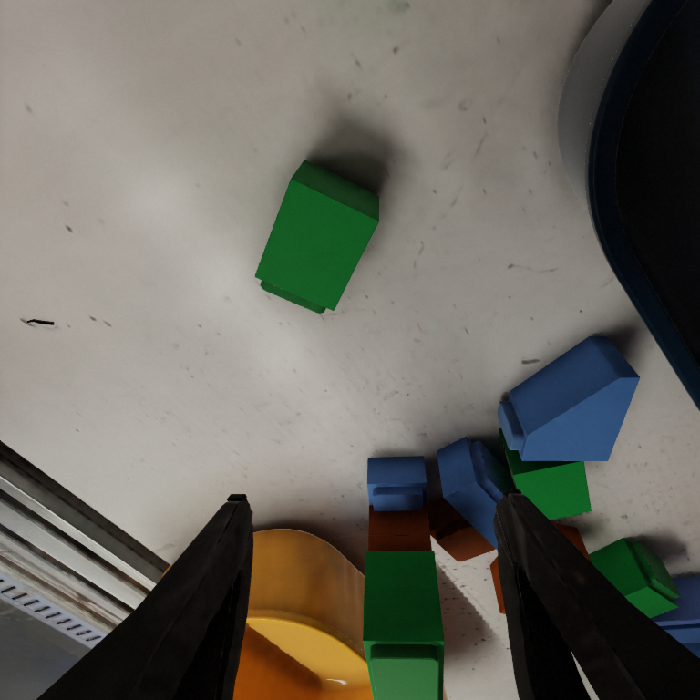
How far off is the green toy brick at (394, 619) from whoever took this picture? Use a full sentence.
The green toy brick at (394, 619) has a depth from the camera of 181 millimeters.
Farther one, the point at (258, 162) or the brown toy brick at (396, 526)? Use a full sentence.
Comparing how far the point at (258, 162) and the brown toy brick at (396, 526) are from the camera, the farther is the brown toy brick at (396, 526).
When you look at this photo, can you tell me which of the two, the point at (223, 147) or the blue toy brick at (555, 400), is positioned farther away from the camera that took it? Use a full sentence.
When the point at (223, 147) and the blue toy brick at (555, 400) are compared by camera distance, the farther is the blue toy brick at (555, 400).
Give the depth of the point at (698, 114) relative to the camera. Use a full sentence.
In this image, the depth of the point at (698, 114) is roughly 152 millimeters.
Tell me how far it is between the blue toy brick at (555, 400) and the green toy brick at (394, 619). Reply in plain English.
Straight-line distance, the blue toy brick at (555, 400) to the green toy brick at (394, 619): 114 millimeters.
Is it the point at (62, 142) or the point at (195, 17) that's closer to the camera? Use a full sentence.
Of the point at (195, 17) and the point at (62, 142), the one nearer the lens is the point at (195, 17).
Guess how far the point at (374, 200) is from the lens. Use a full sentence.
The depth at the point at (374, 200) is 167 millimeters.
